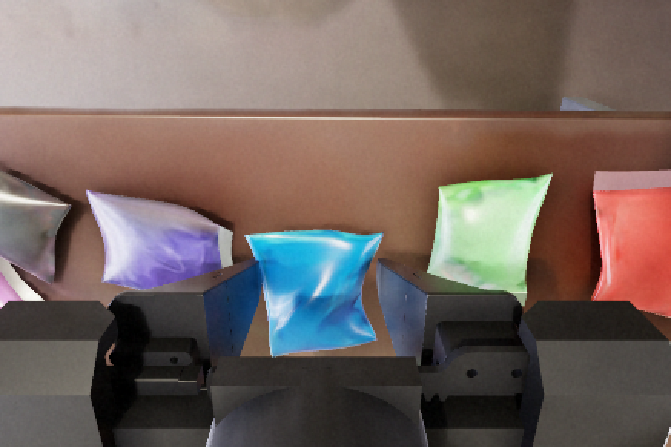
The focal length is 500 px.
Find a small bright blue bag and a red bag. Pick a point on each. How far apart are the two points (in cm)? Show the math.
Small bright blue bag: pixel (317, 264), depth ≈ 20.7 cm
Red bag: pixel (661, 212), depth ≈ 22.7 cm
Offset across the image ≈ 15.8 cm
Depth offset = 22.7 − 20.7 = 2.0 cm
Total distance = √(offset across the image² + depth offset²) = √(15.8² + 2.0²) = 15.9 cm
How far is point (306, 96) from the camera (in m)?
0.856
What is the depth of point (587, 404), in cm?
12.0
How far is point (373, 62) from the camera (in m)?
0.828
